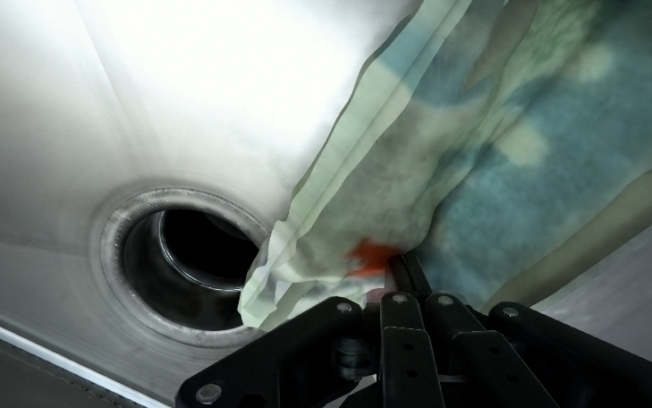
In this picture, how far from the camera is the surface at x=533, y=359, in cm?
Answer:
12.2
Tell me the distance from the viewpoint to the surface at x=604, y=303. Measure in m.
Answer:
0.196
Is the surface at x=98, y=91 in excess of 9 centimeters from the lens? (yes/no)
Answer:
yes
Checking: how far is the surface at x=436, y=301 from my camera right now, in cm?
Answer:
12.3
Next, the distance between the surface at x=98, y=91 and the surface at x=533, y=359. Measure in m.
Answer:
0.204
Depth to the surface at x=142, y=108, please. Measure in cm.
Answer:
17.7
